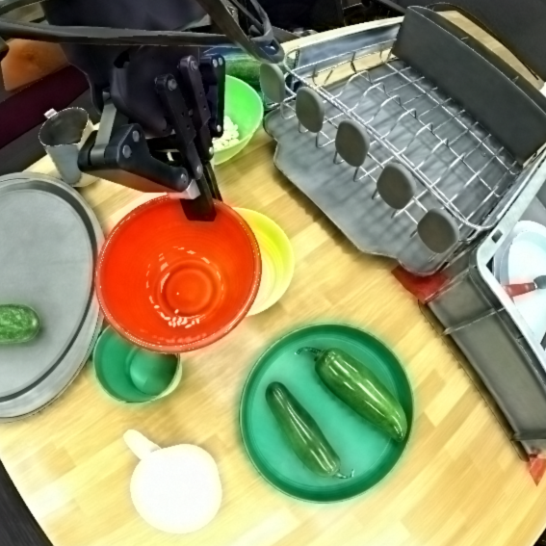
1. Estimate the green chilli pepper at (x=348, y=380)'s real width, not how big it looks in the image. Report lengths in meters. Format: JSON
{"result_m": 0.043}
